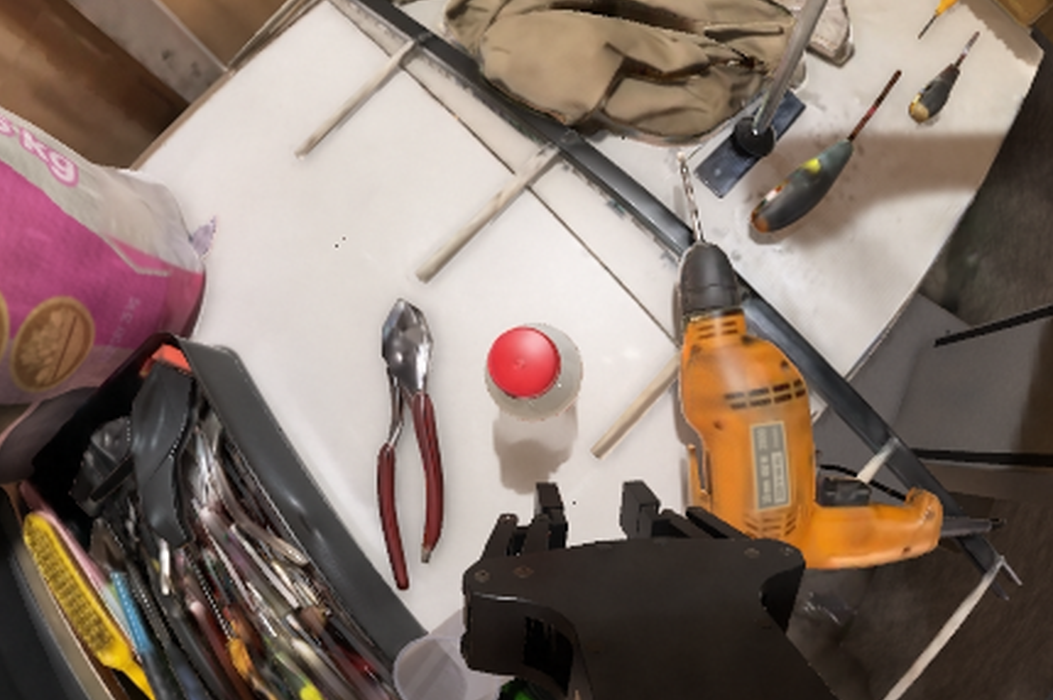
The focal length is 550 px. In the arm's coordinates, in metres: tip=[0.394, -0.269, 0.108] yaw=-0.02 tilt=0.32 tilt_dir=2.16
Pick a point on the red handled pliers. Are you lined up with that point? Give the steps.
Red handled pliers: pixel (407, 331)
Spot straight below the gripper: (582, 459)
Gap right in the picture: about -0.128 m
Gap up in the picture: about 0.090 m
Picture right, in the arm's axes = (cos(yaw), sin(yaw)) = (cos(-0.02), sin(-0.02)) = (1.000, -0.020)
Picture up, in the arm's axes = (-sin(yaw), cos(yaw)) = (0.020, 1.000)
Move = gap right * picture right + gap up * picture up = -0.128 * (1.000, -0.020) + 0.090 * (0.020, 1.000) = (-0.126, 0.093) m
Goal = tip + move = (0.394, -0.269) + (-0.126, 0.093) = (0.268, -0.176) m
Length of the move = sqrt((-0.126)^2 + 0.093^2) = 0.157 m
Lined up (within 0.02 m)? 0.157 >= 0.02, so no
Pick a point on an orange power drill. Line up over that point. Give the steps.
Orange power drill: pixel (770, 480)
Spot straight below the gripper: (582, 459)
Gap right in the picture: about 0.115 m
Gap up in the picture: about -0.013 m
Picture right, in the arm's axes = (cos(yaw), sin(yaw)) = (cos(-0.02), sin(-0.02)) = (1.000, -0.020)
Picture up, in the arm's axes = (-sin(yaw), cos(yaw)) = (0.020, 1.000)
Move = gap right * picture right + gap up * picture up = 0.115 * (1.000, -0.020) + (-0.013) * (0.020, 1.000) = (0.115, -0.015) m
Goal = tip + move = (0.394, -0.269) + (0.115, -0.015) = (0.509, -0.284) m
Length of the move = sqrt(0.115^2 + (-0.015)^2) = 0.116 m
Lined up before moving (within 0.02 m)? 0.116 >= 0.02, so no
